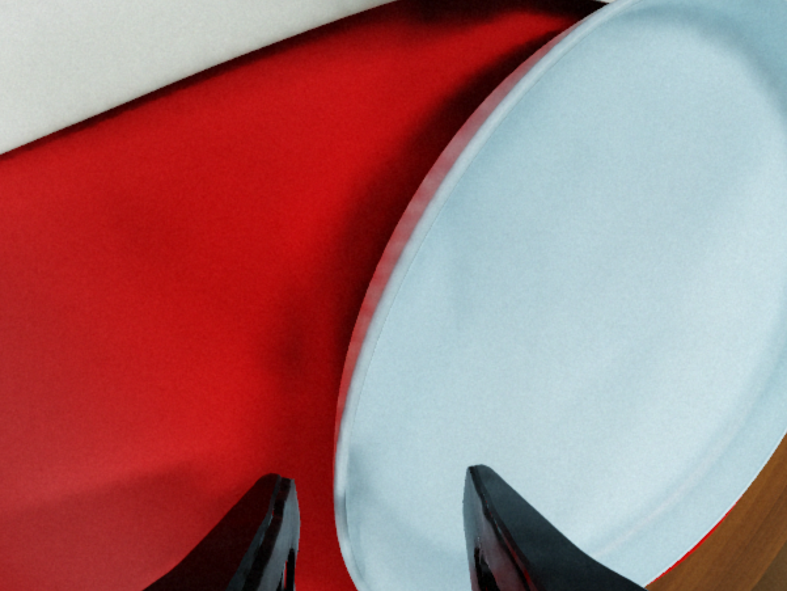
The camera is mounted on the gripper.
Depth to the white spoon, please. 76 mm
Is the white spoon sitting left or right of the fingertips? left
Figure out the three-component gripper-frame offset to the light blue plate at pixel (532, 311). right 35 mm, up 14 mm, forward 41 mm
How deep is pixel (138, 71) relative to the fingertips, in the gripper's pointing direction? 10 mm
You're looking through the wrist camera. How would you move to aim straight at pixel (138, 71)? left 34 mm, up 68 mm
For the next grasp on pixel (726, 419), shift left or shift right? right
